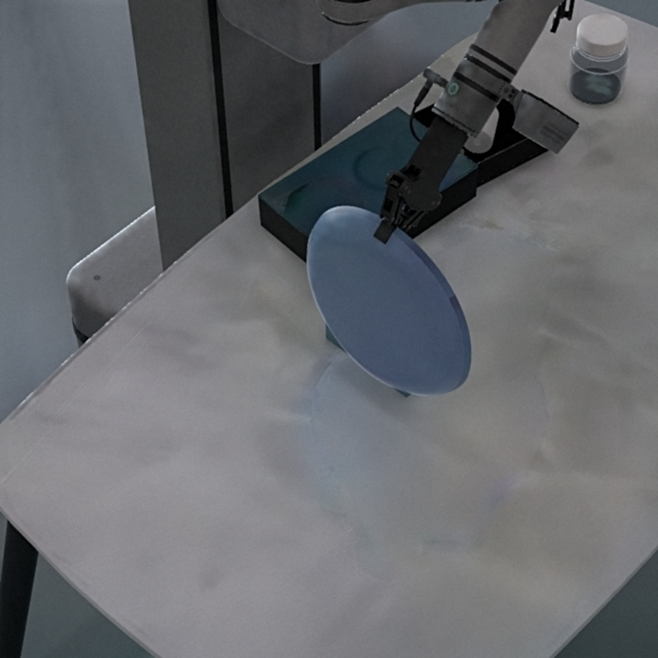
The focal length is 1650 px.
### What's the straight distance from the surface at (415, 191) over to the clear jar at (599, 86)?
My estimate is 0.62 metres.

### Estimate the distance that separates the blue round plate at (380, 328) and the surface at (219, 52).
About 0.55 metres apart.

### Measured from the camera, is the clear jar at (599, 86) farther than the blue round plate at (380, 328)? Reply YES or NO.
YES.

### How much more depth does the surface at (219, 52) have than the surface at (415, 191)?
Estimated 0.46 metres.

### Camera-to-surface at (152, 8) range?
About 2.21 metres from the camera.

